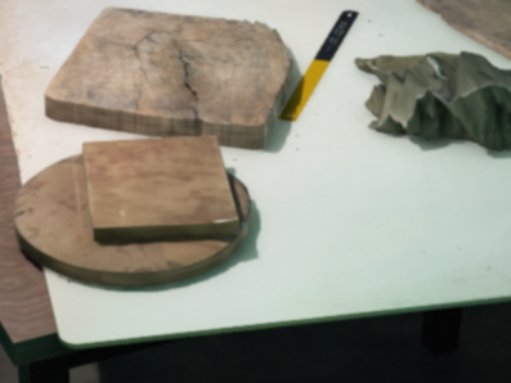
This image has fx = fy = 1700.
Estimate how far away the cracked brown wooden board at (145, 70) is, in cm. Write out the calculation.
Real span ≈ 29.0 cm
Edges: (65, 60), (288, 90)
Apparent span = √((288 - 65)² + (90 - 60)²) = 225 px
Distance = focal length · real span / apparent span = 1700 · 29.0 / 225 = 219.1 cm
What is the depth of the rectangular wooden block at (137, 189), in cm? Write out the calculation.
Real span ≈ 15.8 cm
Edges: (87, 192), (228, 184)
Apparent span = √((228 - 87)² + (192 - 184)²) = 141 px
Distance = focal length · real span / apparent span = 1700 · 15.8 / 141 = 190.5 cm
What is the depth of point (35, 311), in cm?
178.5
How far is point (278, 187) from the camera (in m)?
1.97
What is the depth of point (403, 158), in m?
2.02
